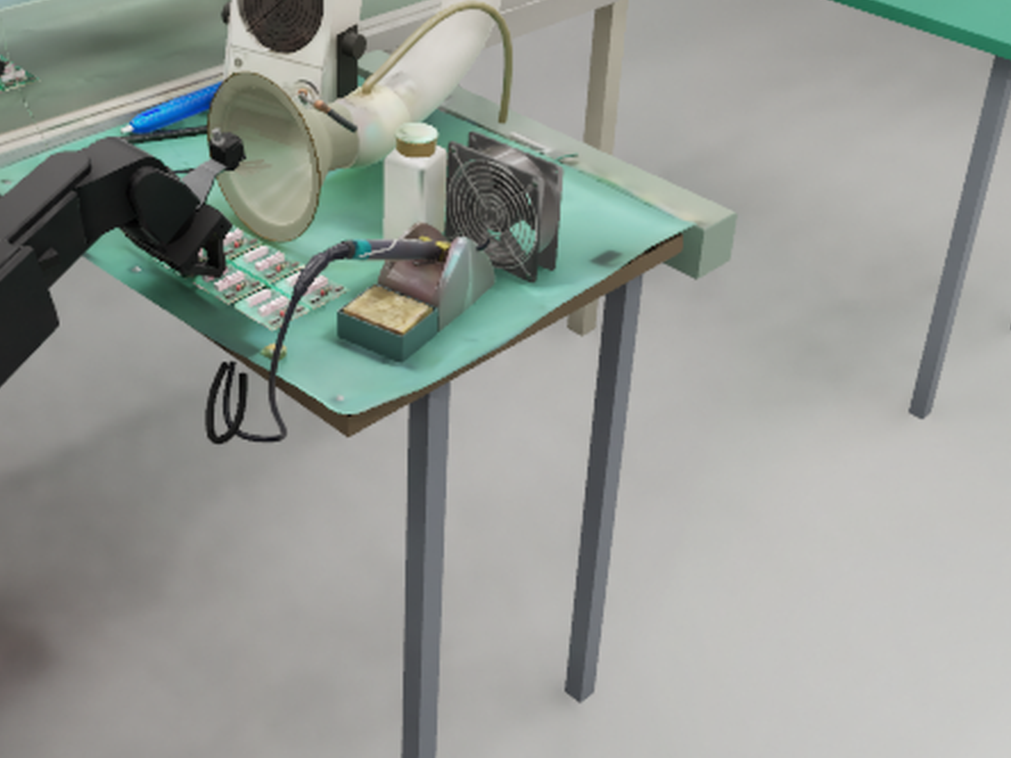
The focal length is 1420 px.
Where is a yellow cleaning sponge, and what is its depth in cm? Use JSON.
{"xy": [374, 312], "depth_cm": 136.6}
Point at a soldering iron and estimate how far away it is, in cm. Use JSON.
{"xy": [388, 253], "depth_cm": 132.2}
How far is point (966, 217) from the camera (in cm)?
235.7
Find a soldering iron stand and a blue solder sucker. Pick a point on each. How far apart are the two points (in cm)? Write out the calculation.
Soldering iron stand: pixel (465, 272), depth ≈ 139.8 cm
Blue solder sucker: pixel (176, 114), depth ≈ 175.0 cm
Gap across the image ≈ 41.0 cm
Depth gap = 175.0 - 139.8 = 35.2 cm
Distance = sqrt(gap across the image^2 + depth gap^2) = sqrt(41.0^2 + 35.2^2) = 54.0 cm
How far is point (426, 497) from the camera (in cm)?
148.2
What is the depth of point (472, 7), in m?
1.703
